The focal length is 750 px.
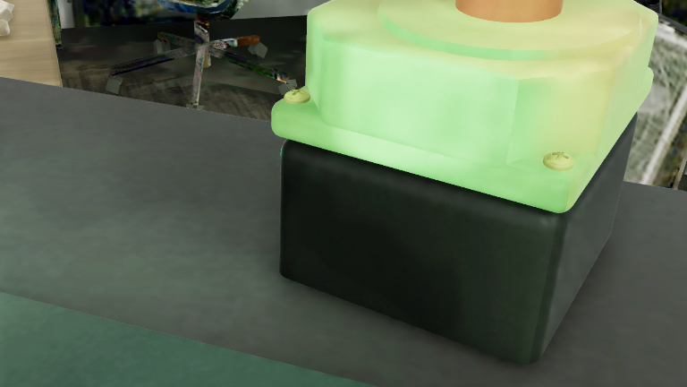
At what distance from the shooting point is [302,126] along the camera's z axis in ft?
0.594

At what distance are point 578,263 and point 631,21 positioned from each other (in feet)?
0.197

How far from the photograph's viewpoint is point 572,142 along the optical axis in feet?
0.530

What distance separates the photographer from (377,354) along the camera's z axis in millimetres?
179

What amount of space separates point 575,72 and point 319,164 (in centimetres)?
6.4

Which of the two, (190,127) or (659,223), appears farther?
(190,127)

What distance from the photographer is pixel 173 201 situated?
0.241 m

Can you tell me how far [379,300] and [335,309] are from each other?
12 millimetres

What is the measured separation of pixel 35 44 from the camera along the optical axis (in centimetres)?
87.3

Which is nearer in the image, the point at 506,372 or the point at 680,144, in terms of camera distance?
the point at 506,372

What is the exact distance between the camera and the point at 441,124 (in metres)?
0.162

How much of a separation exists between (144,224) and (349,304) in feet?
0.236

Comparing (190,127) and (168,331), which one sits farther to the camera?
(190,127)

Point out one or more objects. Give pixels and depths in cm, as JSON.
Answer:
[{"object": "stop button", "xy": [471, 218], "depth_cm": 16.8}]

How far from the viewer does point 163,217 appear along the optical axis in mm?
232

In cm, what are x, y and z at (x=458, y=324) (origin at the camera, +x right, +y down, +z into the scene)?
(2.8, 3.1, 18.1)

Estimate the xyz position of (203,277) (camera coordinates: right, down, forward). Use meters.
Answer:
(-0.038, 0.023, 0.204)

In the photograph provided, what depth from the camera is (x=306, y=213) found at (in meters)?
0.192
